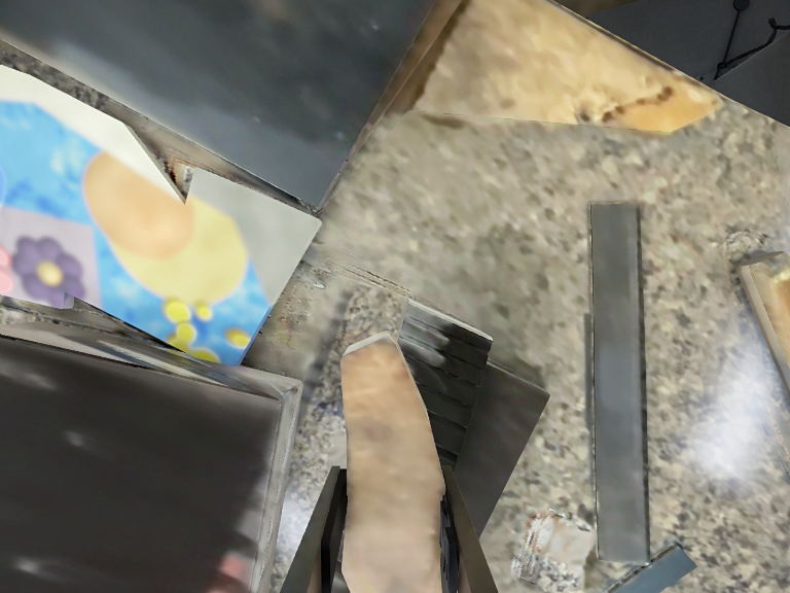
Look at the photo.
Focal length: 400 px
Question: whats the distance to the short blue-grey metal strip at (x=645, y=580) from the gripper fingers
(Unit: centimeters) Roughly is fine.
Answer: 25

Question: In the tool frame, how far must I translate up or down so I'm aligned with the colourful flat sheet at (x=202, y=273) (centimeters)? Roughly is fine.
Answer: 9 up

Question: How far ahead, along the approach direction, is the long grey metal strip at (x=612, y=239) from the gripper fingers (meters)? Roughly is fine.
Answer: 0.12

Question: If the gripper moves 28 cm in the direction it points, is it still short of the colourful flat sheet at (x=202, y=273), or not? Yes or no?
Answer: No

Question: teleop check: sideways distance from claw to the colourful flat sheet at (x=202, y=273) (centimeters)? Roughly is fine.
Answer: 14 to the left

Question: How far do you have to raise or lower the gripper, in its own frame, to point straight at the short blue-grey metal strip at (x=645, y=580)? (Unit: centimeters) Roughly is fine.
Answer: 13 down

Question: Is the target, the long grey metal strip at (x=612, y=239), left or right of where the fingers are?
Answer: right

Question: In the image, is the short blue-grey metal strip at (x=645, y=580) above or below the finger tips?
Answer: Below

